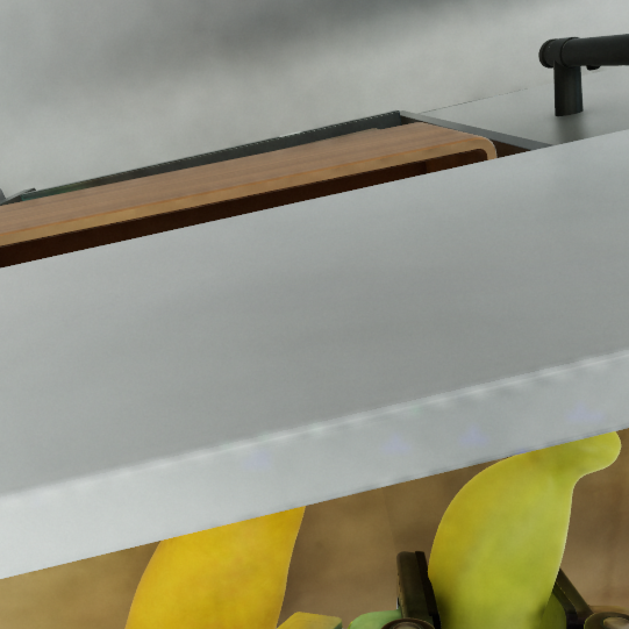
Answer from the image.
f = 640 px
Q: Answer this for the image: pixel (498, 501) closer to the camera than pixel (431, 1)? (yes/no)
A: Yes
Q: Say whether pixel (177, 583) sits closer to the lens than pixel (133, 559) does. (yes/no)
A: Yes
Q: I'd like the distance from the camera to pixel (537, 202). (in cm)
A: 15.4 centimeters
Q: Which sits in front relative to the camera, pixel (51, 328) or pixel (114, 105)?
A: Pixel (51, 328)
